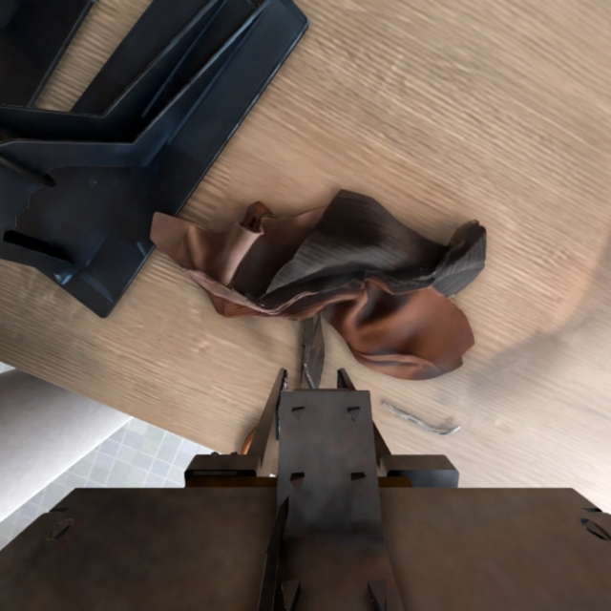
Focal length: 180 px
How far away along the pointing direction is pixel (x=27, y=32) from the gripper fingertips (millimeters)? 15 mm
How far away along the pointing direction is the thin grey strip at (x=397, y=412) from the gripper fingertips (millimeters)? 15 mm
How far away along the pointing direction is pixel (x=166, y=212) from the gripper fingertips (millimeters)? 14 mm
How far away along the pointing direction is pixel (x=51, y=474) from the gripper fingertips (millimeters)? 40 mm
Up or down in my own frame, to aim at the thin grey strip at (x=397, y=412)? Down
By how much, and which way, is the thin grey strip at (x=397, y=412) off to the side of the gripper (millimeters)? 86 mm right
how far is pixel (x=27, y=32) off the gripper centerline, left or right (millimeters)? 220 mm left
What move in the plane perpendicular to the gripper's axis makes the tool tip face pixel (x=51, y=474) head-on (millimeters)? 313 mm left, then 143 mm down
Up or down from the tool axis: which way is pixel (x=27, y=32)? Up
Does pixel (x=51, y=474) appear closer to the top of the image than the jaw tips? No
